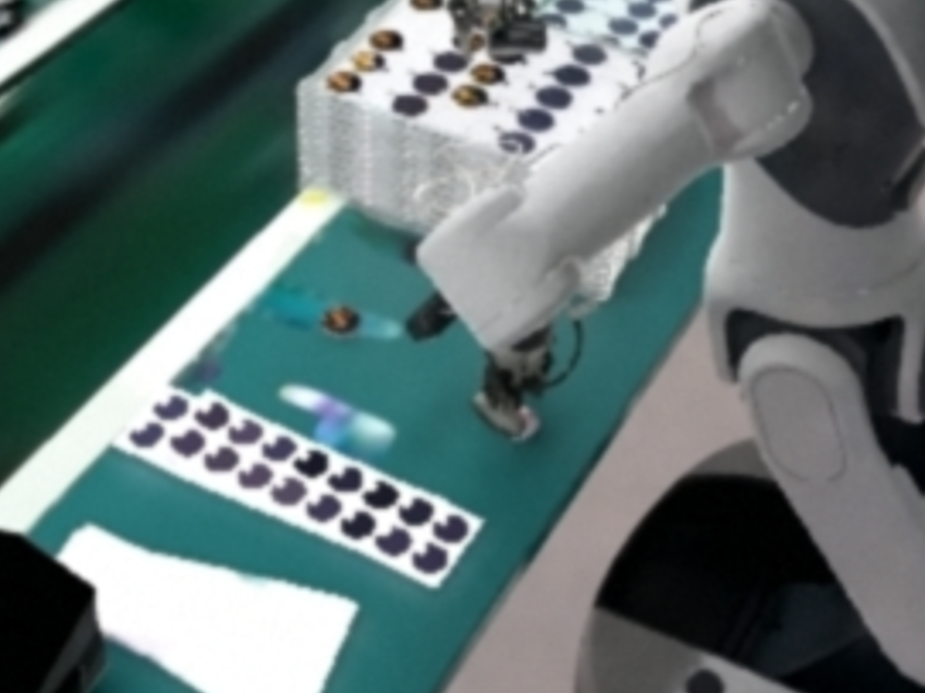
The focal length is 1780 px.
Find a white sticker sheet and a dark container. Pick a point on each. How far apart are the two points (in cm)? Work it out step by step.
White sticker sheet: at (360, 496), depth ≈ 183.8 cm
Dark container: at (35, 646), depth ≈ 151.4 cm
Offset in the image plane ≈ 24.3 cm
Depth offset = 183.8 − 151.4 = 32.4 cm
Distance = √(offset in the image plane² + depth offset²) = √(24.3² + 32.4²) = 40.5 cm
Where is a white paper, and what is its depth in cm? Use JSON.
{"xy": [237, 636], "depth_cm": 168.8}
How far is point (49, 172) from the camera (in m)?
2.22
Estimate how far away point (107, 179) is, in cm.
221.6
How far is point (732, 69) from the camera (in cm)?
153.1
